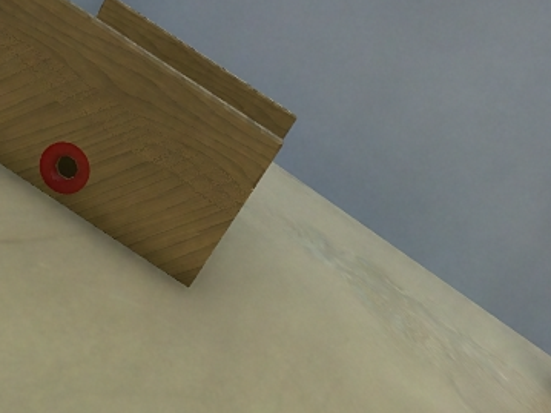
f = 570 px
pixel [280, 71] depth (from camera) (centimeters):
48.5
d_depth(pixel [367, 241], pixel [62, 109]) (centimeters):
23.3
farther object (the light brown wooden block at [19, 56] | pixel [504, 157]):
pixel [504, 157]
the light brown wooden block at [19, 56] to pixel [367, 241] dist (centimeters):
28.5
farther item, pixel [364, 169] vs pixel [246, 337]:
pixel [364, 169]
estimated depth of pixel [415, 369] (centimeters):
24.2
